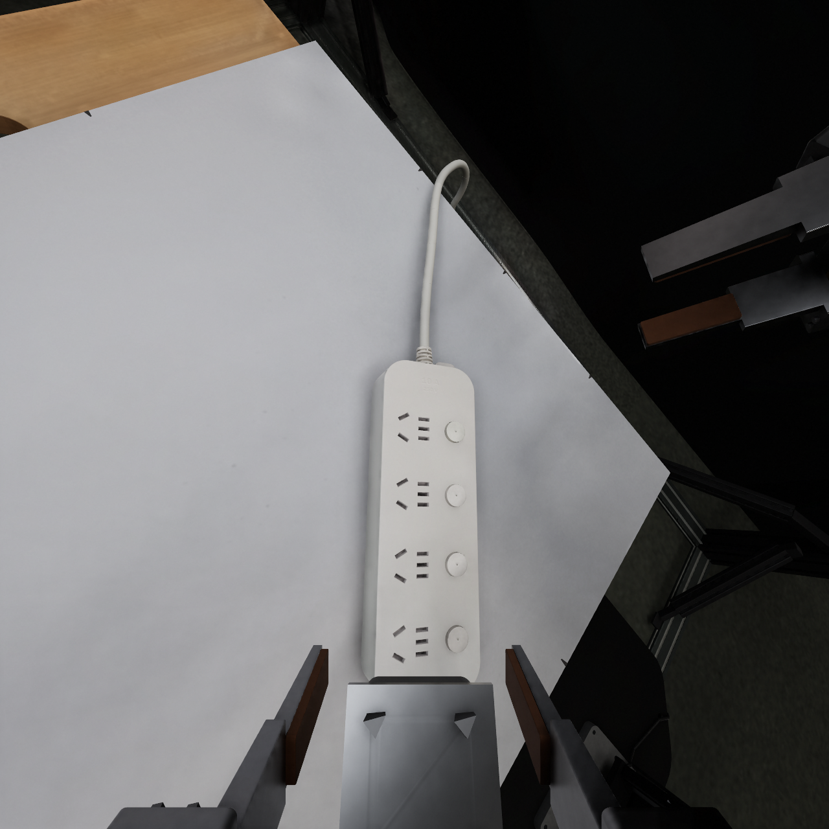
The left/right displacement of the white power cord located at <430, 240> relative to the tool tip is 1.1 cm to the right.
The gripper's remaining advance to be level with the white power cord located at <430, 240> is 14.2 cm.
On the wrist cam picture, the white power cord located at <430, 240> is away from where the fingers aim, vertically, by 24.4 cm up.
The Euclidean distance from the gripper fingertips to the white power strip located at <423, 538> is 8.1 cm.
Along the tool axis, the spot at <128, 744> sits beyond the tool tip by 2.9 cm.
Relative to my fingers, the spot at <349, 313> is on my left.
The lateral offset of the spot at <128, 744> from the gripper fingertips is 14.3 cm to the left.
The sideways correction needed to align the end effector with the spot at <176, 309> is 15.0 cm to the left.
